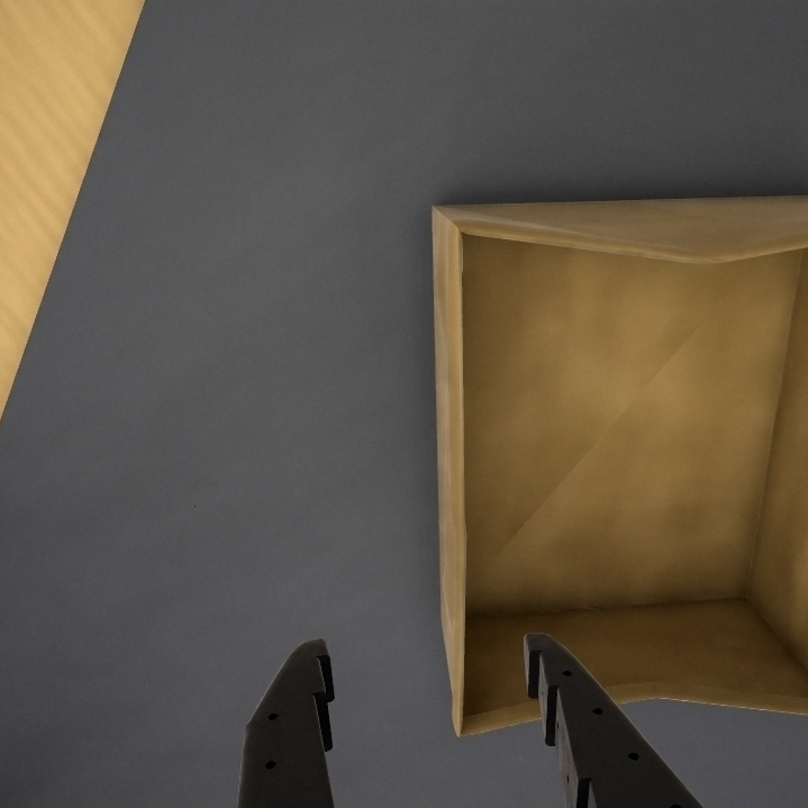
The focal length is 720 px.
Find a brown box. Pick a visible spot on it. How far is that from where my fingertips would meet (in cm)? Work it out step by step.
Where the fingertips would meet: at (455, 644), depth ≈ 14.2 cm
Brown box: at (634, 409), depth ≈ 20.6 cm
Ahead = object depth - fingertip depth = 20.6 - 14.2 = 6.4 cm
Right of the fingertips ≈ 5.3 cm
Down from the fingertips ≈ -4.9 cm
Straight-line distance = sqrt(ahead^2 + right^2 + down^2) = sqrt(6.4^2 + 5.3^2 + (-4.9)^2) = 9.6 cm
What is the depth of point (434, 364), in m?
0.197
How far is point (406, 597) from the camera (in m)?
0.223
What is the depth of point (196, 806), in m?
0.246
